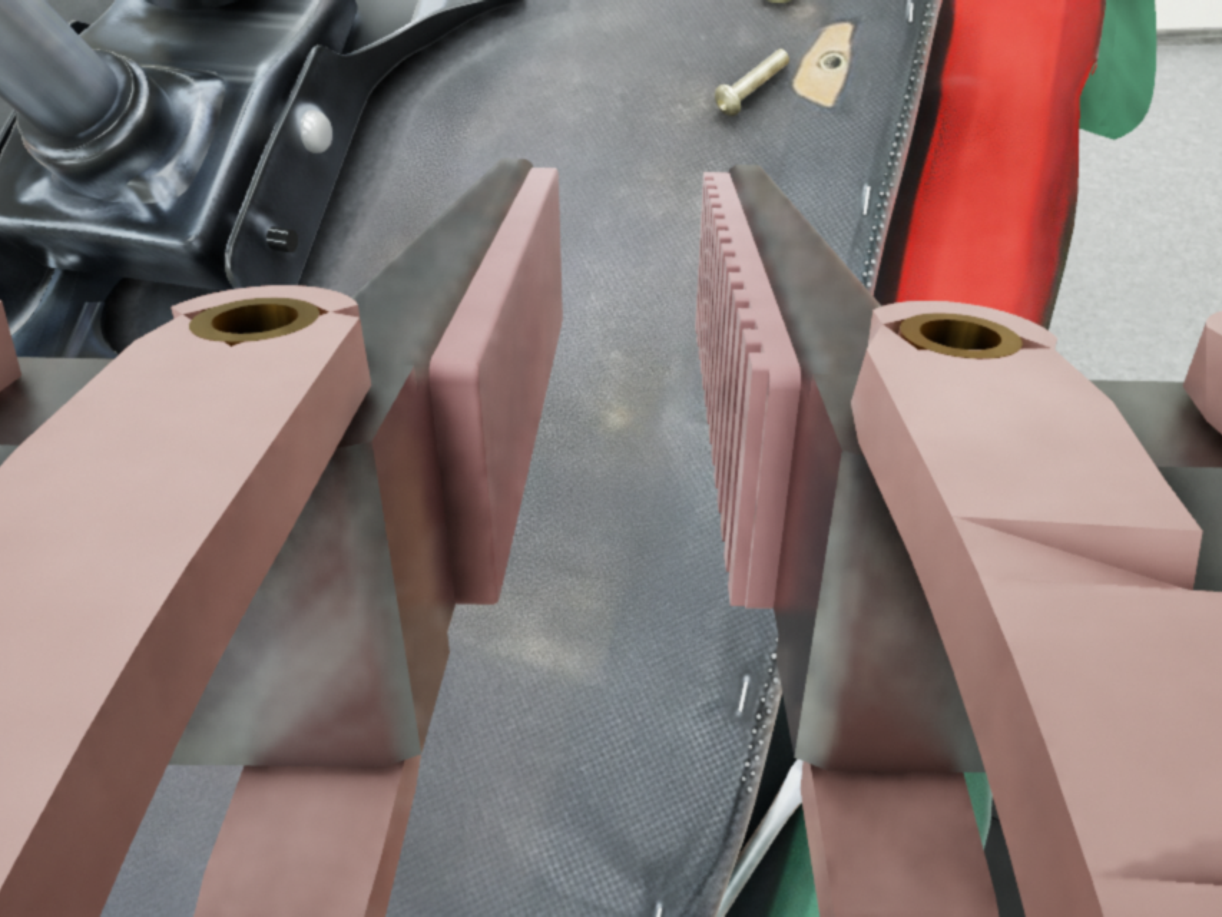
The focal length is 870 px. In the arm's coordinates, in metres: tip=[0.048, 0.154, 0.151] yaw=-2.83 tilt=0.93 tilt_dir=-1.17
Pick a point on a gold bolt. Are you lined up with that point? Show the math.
Gold bolt: at (748, 82)
Where the gripper would land, going straight down: (691, 580)
Gap right in the image ≈ 0.021 m
Gap up in the image ≈ 0.173 m
Image right, in the arm's axes = (cos(yaw), sin(yaw)) = (cos(-2.83), sin(-2.83)) = (-0.952, -0.307)
Image up, in the arm's axes = (-sin(yaw), cos(yaw)) = (0.307, -0.952)
Move = gap right * image right + gap up * image up = 0.021 * (-0.952, -0.307) + 0.173 * (0.307, -0.952) = (0.033, -0.171) m
Target = tip + move = (0.048, 0.154) + (0.033, -0.171) = (0.081, -0.017) m
Length of the move = sqrt(0.033^2 + (-0.171)^2) = 0.174 m
Lined up (within 0.02 m)? 0.174 >= 0.02, so no
